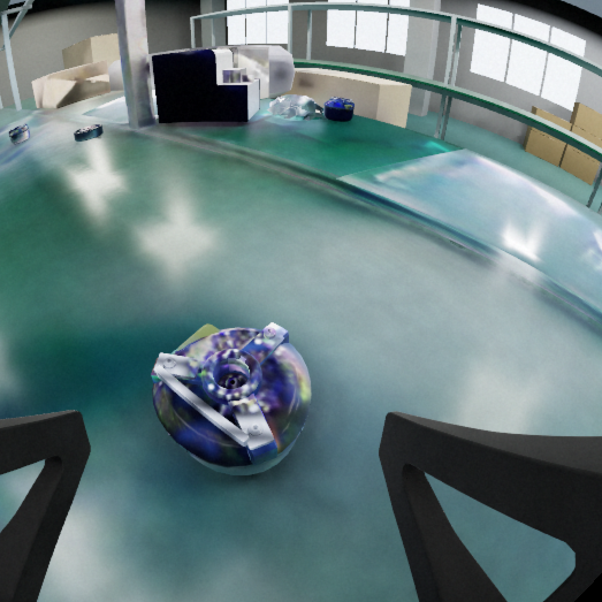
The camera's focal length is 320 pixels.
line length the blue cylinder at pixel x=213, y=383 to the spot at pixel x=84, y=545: 102 millimetres
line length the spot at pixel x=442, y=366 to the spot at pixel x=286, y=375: 107 millimetres
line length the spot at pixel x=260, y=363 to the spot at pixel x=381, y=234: 192 millimetres
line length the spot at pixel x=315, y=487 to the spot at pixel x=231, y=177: 318 millimetres
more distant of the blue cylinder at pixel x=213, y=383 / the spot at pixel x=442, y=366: the spot at pixel x=442, y=366
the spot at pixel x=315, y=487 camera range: 125 millimetres
